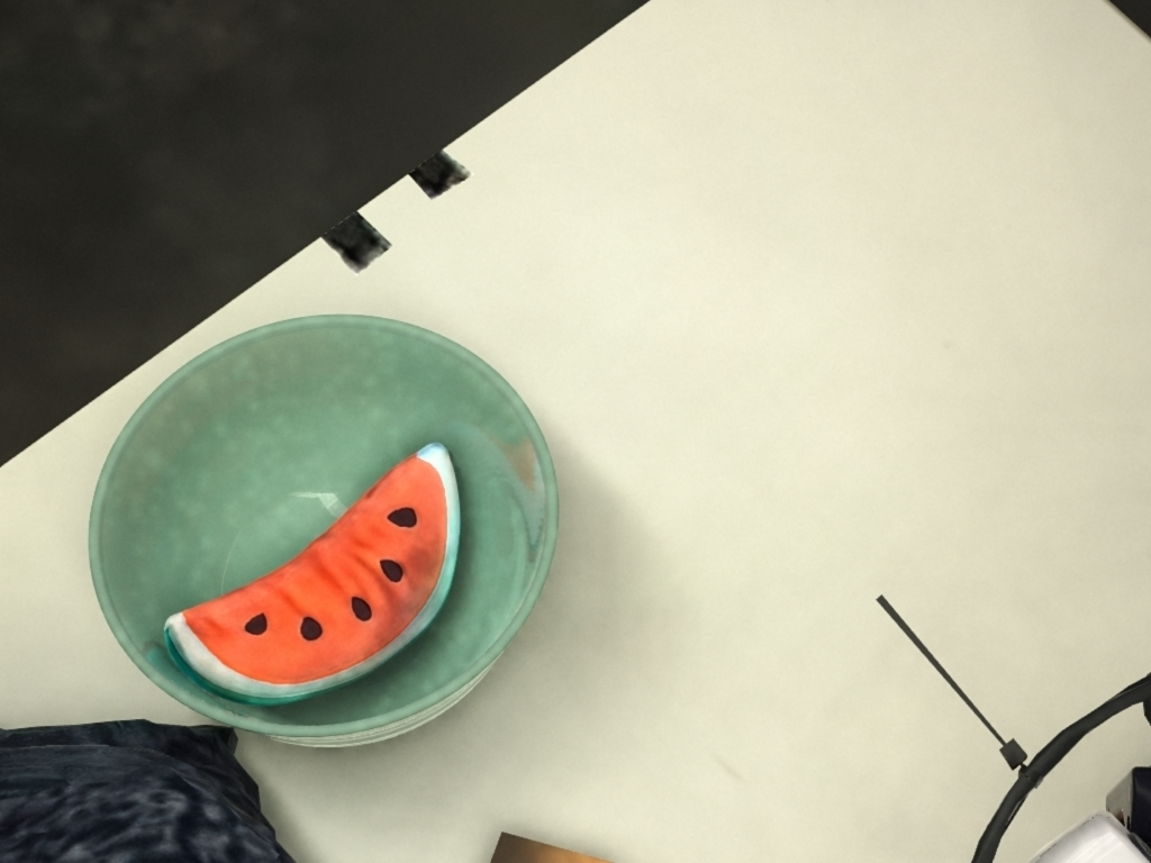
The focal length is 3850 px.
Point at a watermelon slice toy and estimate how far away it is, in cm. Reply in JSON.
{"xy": [253, 659], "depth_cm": 136.0}
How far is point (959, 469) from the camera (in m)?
1.444
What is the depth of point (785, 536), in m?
1.437
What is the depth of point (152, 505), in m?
1.394
